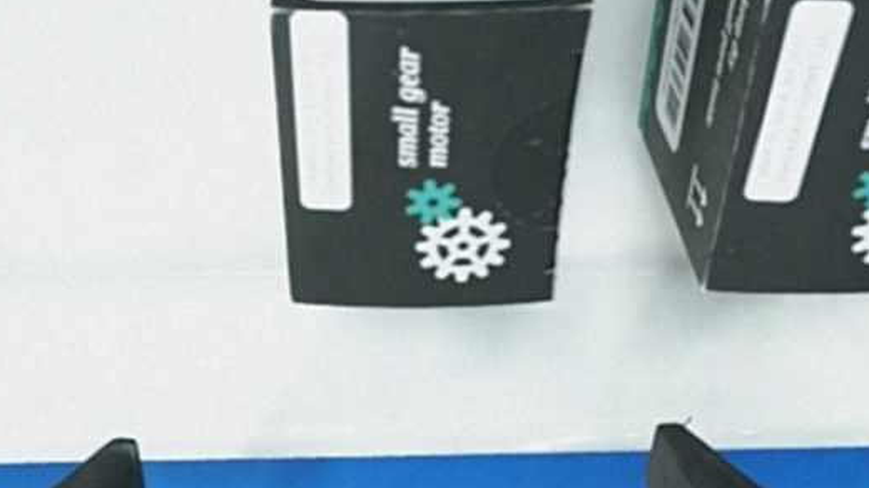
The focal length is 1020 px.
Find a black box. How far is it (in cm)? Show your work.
Pixel: (368, 50)
Opposite edges: (275, 110), (579, 102)
Size in pixels = √((579 − 275)² + (110 − 102)²) = 304 px
True size ≈ 4.6 cm
Depth = focal length × true size ÷ size in pixels = 1020 × 4.6 ÷ 304 = 15.4 cm
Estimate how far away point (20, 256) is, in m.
0.246
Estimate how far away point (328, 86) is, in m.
0.153
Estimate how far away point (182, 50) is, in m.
0.212
